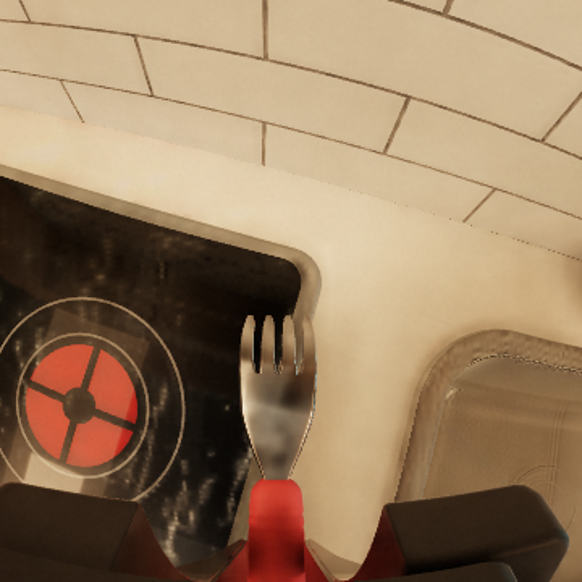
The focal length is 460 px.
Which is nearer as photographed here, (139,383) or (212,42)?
(212,42)

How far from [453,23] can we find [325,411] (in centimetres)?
14.8

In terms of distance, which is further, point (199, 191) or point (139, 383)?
point (199, 191)

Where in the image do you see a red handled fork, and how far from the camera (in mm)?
(272,516), 143 mm

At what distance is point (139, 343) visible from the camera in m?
0.182

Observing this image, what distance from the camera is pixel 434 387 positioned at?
0.183 meters

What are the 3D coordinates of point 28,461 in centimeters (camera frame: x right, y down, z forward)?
(-11.1, 7.6, 16.6)

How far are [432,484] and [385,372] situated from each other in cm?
10.1

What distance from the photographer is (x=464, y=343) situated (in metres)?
0.188

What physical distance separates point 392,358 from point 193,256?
0.311ft

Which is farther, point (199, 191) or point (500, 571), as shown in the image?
point (199, 191)

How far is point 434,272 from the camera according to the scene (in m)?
0.201

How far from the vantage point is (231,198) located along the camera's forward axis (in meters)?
0.205

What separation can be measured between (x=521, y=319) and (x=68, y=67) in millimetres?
235

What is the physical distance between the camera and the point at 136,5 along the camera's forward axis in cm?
12.4

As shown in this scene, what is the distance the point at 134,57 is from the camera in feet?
0.497

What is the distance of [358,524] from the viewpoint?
17.3 centimetres

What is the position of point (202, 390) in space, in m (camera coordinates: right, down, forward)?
(-0.035, 0.040, 0.179)
